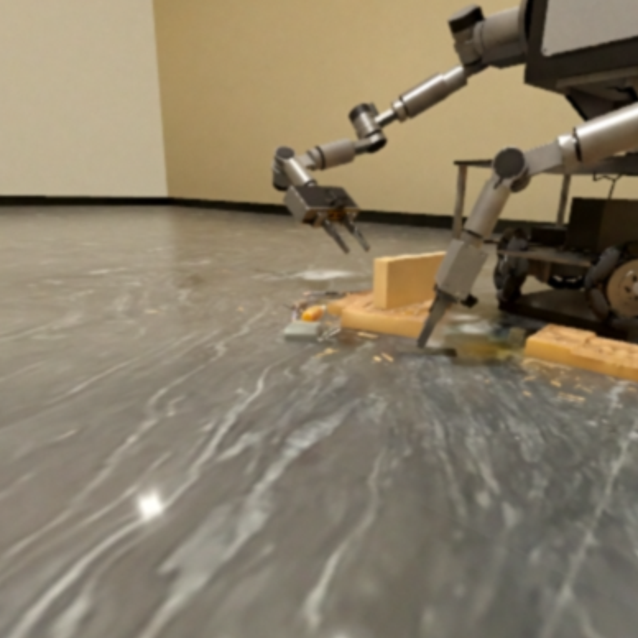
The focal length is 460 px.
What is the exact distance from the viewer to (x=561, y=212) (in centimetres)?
130.6

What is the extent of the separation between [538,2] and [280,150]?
0.611 meters

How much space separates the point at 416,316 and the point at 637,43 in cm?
60.5

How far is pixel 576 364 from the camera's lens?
0.735 metres

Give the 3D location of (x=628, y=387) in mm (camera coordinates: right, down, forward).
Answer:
(465, 101, 655)

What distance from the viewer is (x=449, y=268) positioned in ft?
2.216

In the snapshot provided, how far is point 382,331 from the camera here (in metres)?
0.907

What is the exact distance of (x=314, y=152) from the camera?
1.154 m

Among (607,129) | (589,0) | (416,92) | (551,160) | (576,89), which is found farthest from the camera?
(416,92)

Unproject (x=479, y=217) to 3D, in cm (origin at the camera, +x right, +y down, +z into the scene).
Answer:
(25.6, -15.8, 70.9)

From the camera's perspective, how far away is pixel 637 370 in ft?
2.215

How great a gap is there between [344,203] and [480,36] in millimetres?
540

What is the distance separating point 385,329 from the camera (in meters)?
0.903

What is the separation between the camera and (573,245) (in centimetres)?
97.9

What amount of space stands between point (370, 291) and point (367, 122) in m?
0.447

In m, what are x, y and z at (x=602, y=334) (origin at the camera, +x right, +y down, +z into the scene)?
(0.584, 0.031, 0.904)

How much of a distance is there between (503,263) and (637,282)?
0.281 meters

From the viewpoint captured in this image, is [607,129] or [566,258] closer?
[607,129]

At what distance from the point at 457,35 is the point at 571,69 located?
35.7 cm

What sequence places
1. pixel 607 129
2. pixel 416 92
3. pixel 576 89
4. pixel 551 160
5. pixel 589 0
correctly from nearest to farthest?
pixel 607 129 < pixel 551 160 < pixel 589 0 < pixel 576 89 < pixel 416 92

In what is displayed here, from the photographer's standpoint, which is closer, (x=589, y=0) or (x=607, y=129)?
(x=607, y=129)

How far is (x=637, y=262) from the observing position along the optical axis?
2.712ft

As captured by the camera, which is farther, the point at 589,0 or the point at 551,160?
the point at 589,0
